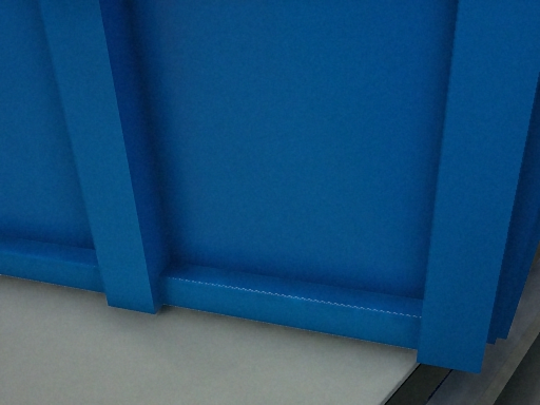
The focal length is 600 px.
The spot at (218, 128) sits 124 millimetres from the camera.
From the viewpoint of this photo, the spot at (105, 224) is 134 millimetres away.
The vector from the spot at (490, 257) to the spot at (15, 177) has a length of 113 millimetres.
